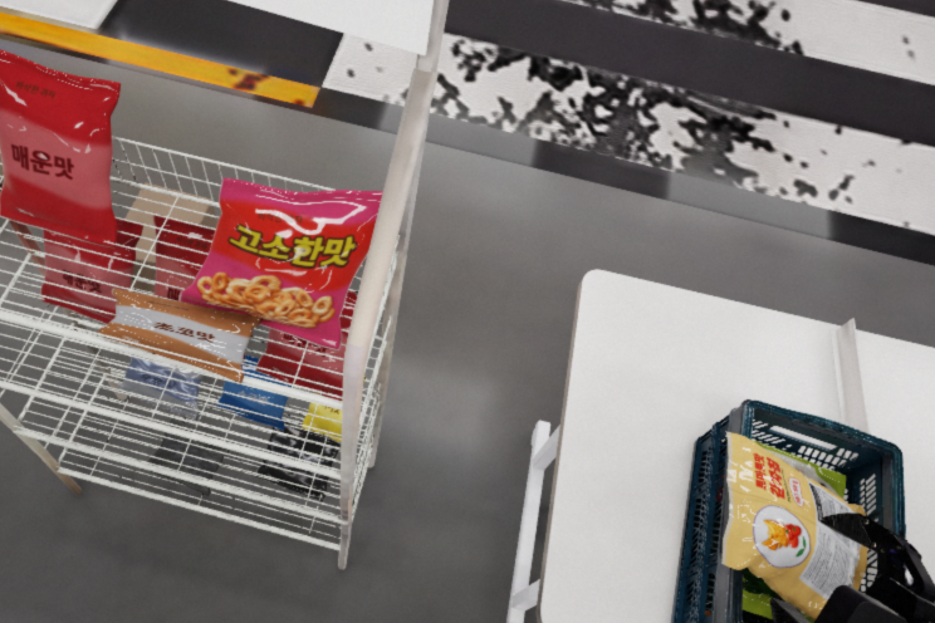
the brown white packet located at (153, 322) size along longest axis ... 18.0 centimetres.
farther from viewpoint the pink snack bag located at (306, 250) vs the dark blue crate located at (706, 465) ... The dark blue crate.
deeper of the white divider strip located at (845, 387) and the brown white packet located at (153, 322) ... The white divider strip.
